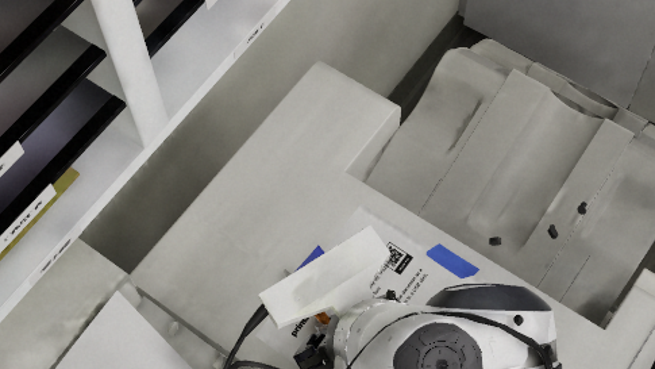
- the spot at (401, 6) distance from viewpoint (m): 2.14
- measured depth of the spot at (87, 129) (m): 0.75
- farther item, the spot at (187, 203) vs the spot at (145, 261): spot at (187, 203)
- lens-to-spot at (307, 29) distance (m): 1.78
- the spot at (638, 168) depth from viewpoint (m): 1.26
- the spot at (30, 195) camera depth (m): 0.72
